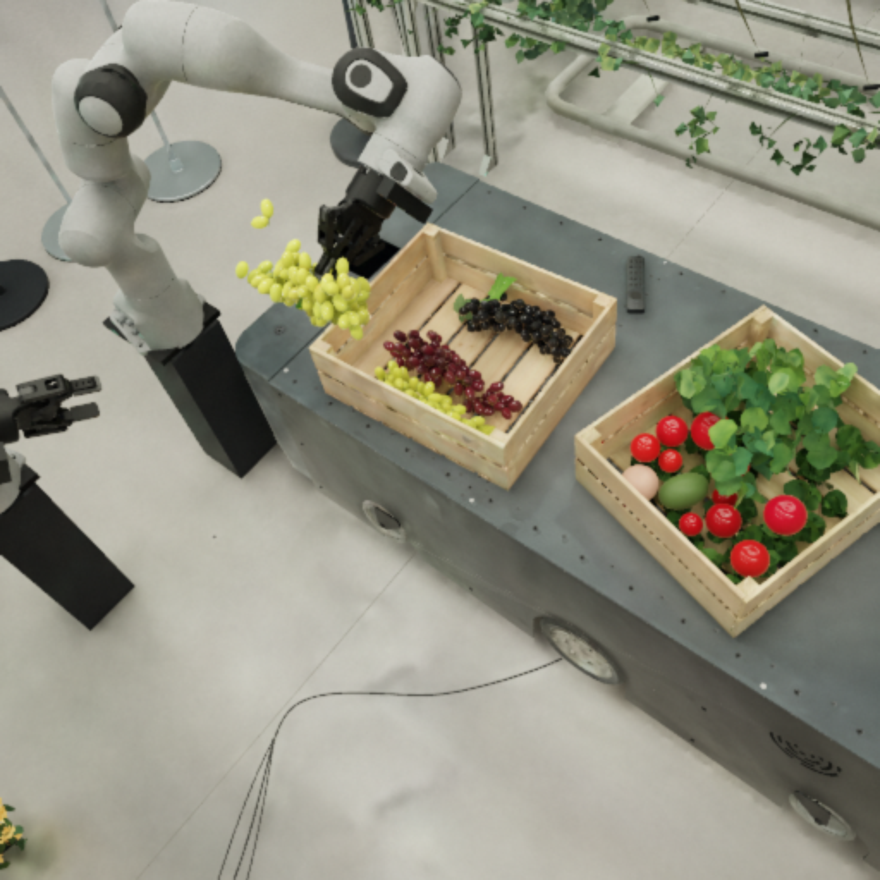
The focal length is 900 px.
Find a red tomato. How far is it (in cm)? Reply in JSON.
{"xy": [748, 562], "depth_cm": 135.7}
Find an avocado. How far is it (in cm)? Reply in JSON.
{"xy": [695, 487], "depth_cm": 146.5}
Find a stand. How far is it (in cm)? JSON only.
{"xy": [188, 160], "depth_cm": 300.9}
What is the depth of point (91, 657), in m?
2.059
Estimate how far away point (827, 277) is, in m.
2.397
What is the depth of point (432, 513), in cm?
174.6
